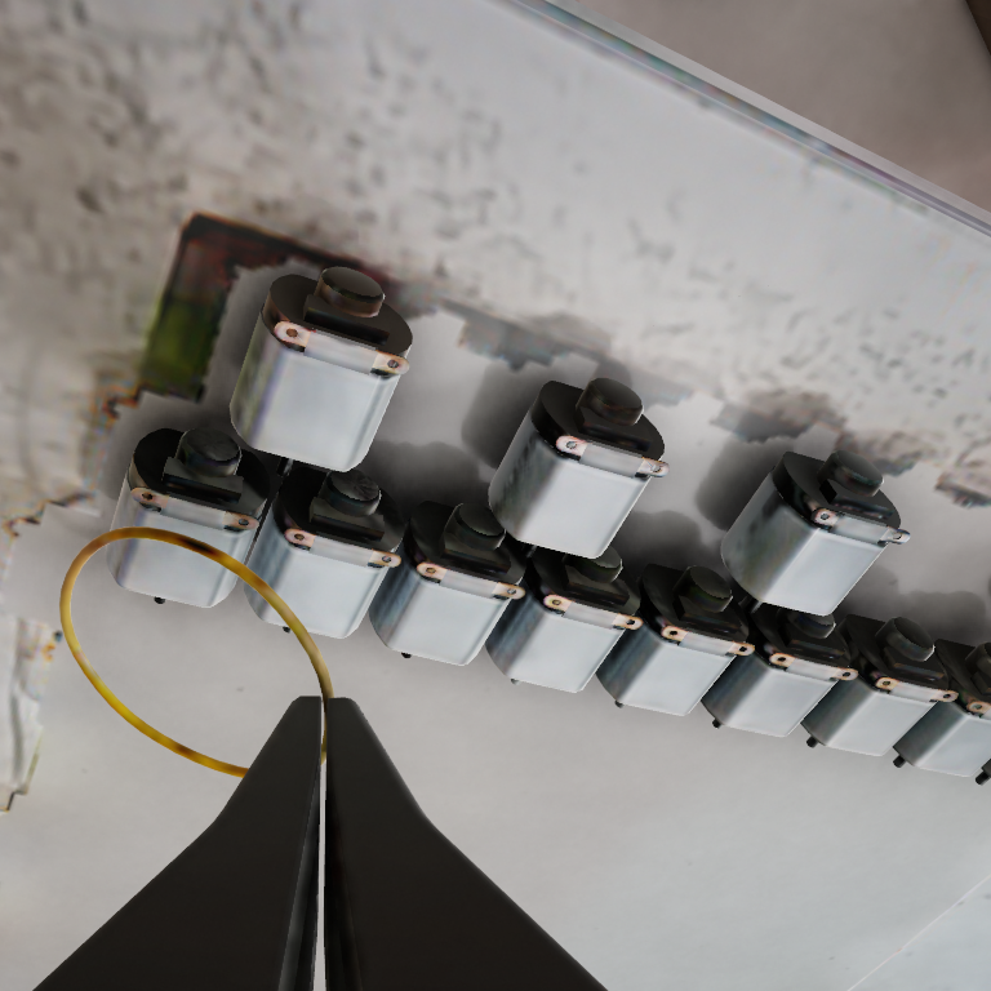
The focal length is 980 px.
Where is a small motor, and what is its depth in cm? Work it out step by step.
Location: (832, 541)
Edge pixels: (747, 590), (876, 468)
Span in pixels = sqrt((876 - 747)^2 + (590 - 468)^2) = 178 px
True span ≈ 2.5 cm
Depth = focal length * true span / span in pixels = 980 * 2.5 / 178 = 13.8 cm
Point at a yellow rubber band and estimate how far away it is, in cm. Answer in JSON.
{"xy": [80, 657], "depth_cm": 13.4}
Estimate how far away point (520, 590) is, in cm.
14.0
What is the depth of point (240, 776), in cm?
13.3
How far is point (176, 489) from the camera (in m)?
0.127
